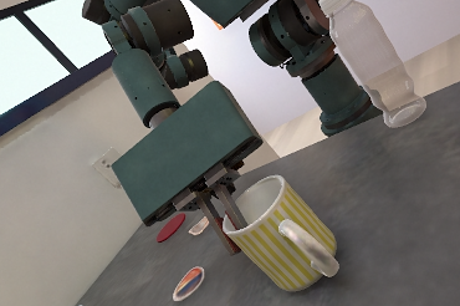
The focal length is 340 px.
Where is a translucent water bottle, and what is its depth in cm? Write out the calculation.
Location: (377, 70)
Opposite edges: (339, 5), (412, 120)
Size in the image = √((412 − 339)² + (120 − 5)²) = 136 px
Real size ≈ 17.4 cm
Depth = focal length × real size ÷ size in the image = 340 × 17.4 ÷ 136 = 43.5 cm
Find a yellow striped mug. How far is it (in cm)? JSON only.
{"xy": [305, 245], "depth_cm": 28.0}
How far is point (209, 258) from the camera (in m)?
0.543
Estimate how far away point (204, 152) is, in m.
0.346
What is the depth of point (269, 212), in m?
0.306
